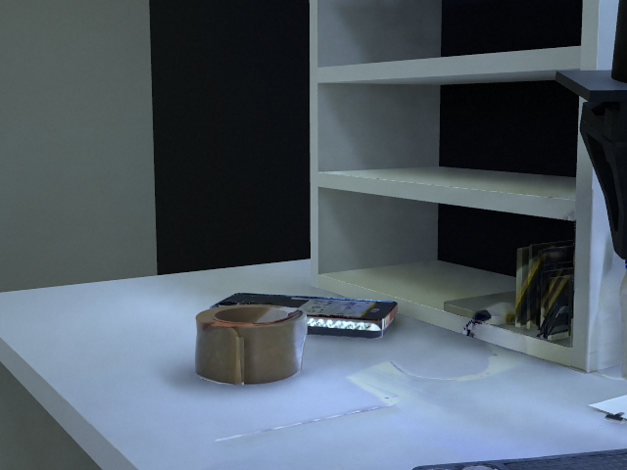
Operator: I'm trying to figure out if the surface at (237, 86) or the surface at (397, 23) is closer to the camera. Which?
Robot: The surface at (397, 23)
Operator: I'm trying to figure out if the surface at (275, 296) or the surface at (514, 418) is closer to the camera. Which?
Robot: The surface at (514, 418)
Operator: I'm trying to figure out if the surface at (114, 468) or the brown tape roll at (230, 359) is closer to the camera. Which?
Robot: The surface at (114, 468)
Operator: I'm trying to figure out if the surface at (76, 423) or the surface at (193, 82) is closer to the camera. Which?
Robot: The surface at (76, 423)
